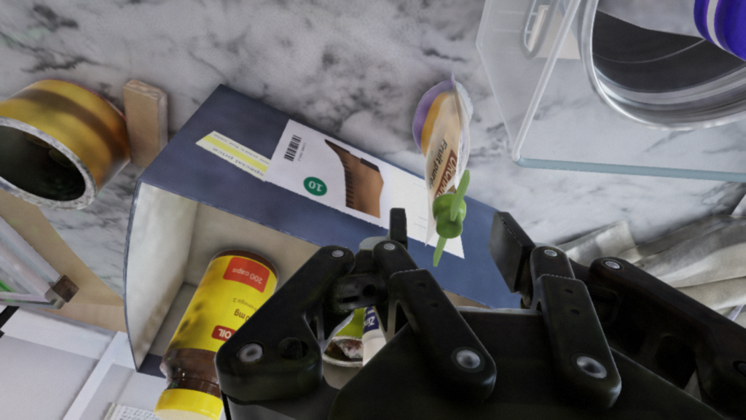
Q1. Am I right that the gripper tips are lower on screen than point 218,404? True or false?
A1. false

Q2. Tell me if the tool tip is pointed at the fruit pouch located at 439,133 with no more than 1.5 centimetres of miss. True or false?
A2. false

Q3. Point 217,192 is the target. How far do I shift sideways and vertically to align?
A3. 12.4 centimetres to the left; 0.8 centimetres up

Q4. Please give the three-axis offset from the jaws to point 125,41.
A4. 21.5 centimetres to the left; 8.8 centimetres up; 10.8 centimetres forward

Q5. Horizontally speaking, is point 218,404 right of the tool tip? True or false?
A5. false

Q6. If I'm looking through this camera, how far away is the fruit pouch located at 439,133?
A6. 20.7 centimetres

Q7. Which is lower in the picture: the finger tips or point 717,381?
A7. point 717,381

